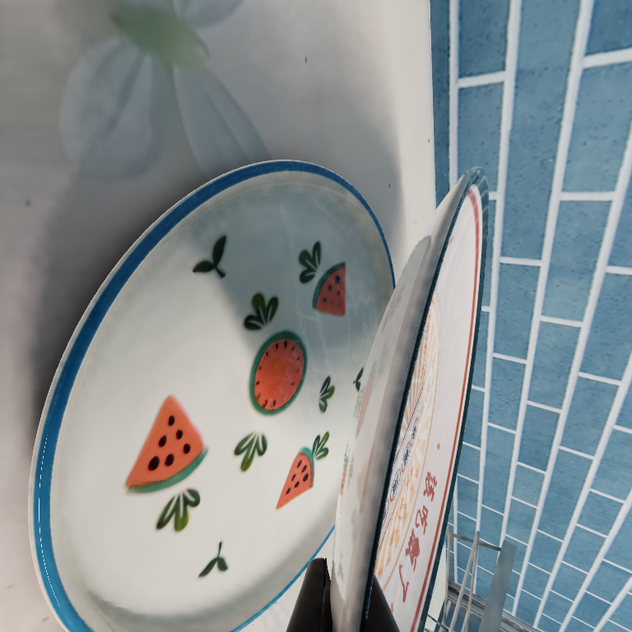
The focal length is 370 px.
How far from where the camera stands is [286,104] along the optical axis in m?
0.161

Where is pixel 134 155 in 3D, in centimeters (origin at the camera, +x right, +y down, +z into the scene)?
(-5.6, -4.9, 11.4)

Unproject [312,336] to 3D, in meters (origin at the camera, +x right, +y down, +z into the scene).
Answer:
(-0.002, 0.010, 0.193)

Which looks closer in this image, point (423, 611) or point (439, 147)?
point (423, 611)

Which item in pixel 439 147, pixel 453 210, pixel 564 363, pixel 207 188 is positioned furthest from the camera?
pixel 564 363

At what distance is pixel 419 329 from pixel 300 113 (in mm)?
146

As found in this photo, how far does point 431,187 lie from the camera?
31.5 cm

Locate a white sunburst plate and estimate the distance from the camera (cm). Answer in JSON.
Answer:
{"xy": [425, 420], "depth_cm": 17.3}

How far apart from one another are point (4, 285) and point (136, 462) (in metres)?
0.065

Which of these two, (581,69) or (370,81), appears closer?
(370,81)

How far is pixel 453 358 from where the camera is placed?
0.200m

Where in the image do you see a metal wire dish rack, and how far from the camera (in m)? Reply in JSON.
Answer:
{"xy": [491, 604], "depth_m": 0.319}

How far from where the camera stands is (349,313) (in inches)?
8.66

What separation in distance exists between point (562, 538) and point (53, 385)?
71.0 centimetres

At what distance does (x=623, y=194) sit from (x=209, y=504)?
1.132ft

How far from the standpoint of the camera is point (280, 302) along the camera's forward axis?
0.167m

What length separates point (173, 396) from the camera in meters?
0.130

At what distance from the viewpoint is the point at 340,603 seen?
0.060 metres

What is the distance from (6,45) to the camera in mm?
86
